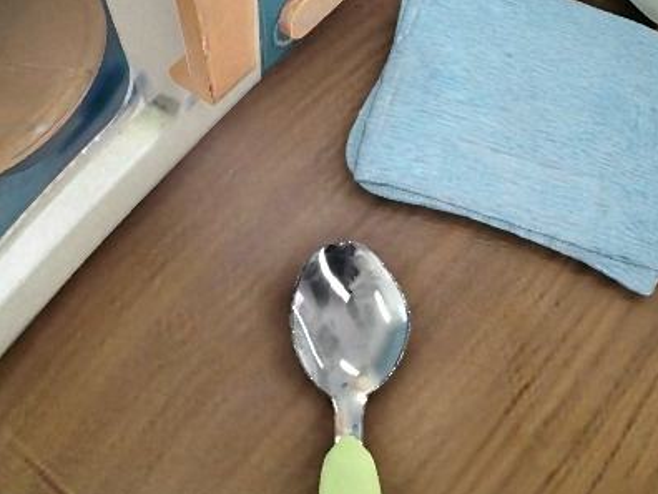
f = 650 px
1. How far does the surface at [215, 381] lie from the point of view of this shot?
about 18.2 cm
2. For this image, determine the depth of the light blue folded towel at [464, 117].
about 20.8 cm
3. Is the camera closer to the surface at [539, 469] than to the surface at [223, 218]? Yes or no?
yes
4. Tell me the distance from the viewpoint to the surface at [303, 213].
about 20.2 cm
5. what's the real distance the surface at [303, 213] to the surface at [215, 381]
about 5.8 cm
6. What distance separates the surface at [565, 468] from the camera?
about 17.1 cm
7. Say how far the light blue folded towel at [464, 117] is from the surface at [223, 218].
about 8.4 cm
